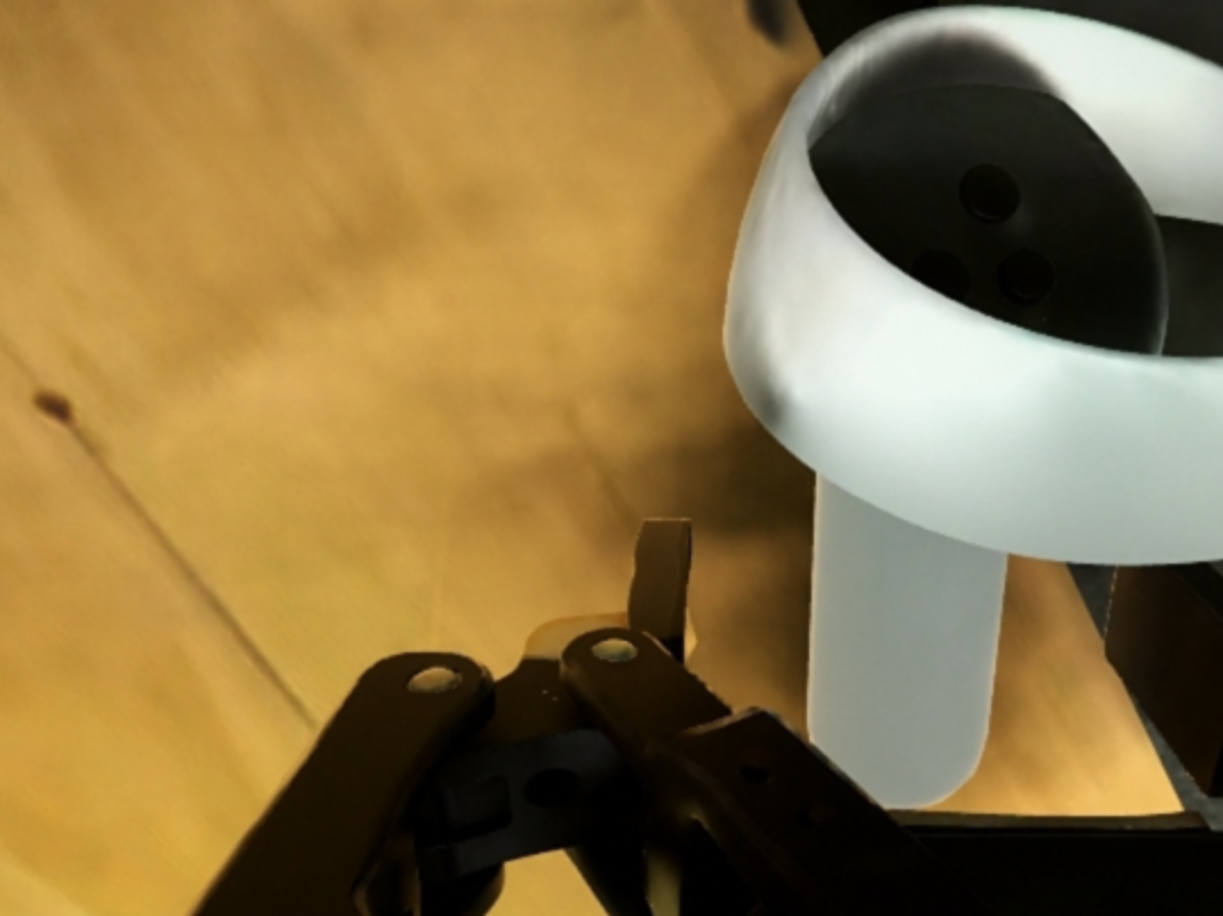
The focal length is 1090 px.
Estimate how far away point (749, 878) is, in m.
0.082
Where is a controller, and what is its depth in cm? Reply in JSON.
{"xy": [955, 392], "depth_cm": 12.7}
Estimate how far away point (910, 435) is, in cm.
13.0
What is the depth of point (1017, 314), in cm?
15.0
